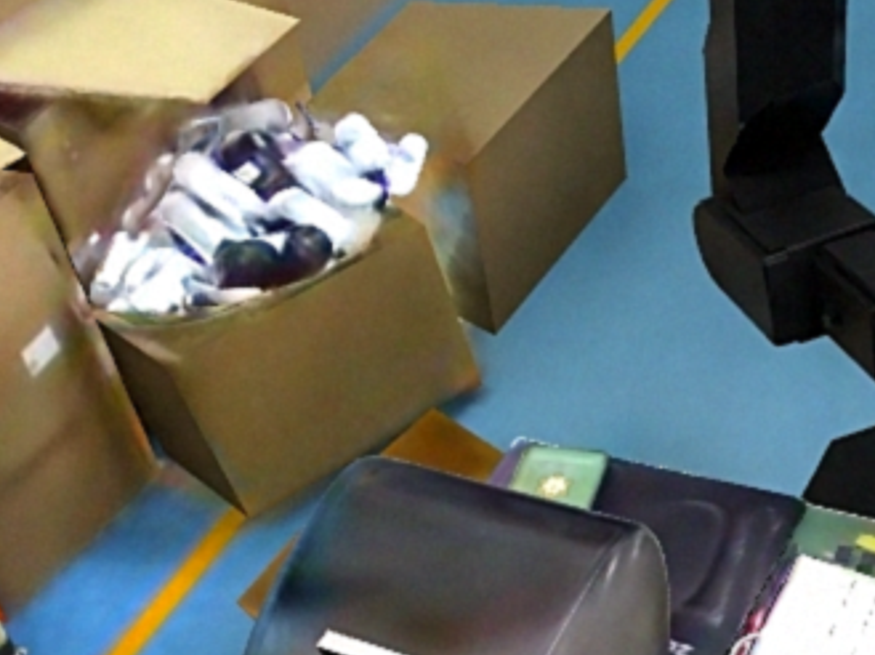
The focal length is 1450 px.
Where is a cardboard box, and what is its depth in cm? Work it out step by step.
Position in the image: (291, 371)
Edges: (146, 418), (454, 306)
Apparent span = √((454 - 146)² + (418 - 306)²) = 328 px
Real span ≈ 54.2 cm
Distance = focal length × real span / apparent span = 1450 × 54.2 / 328 = 239.6 cm
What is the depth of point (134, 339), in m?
2.238
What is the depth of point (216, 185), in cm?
226.4
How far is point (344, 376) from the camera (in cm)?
232.2
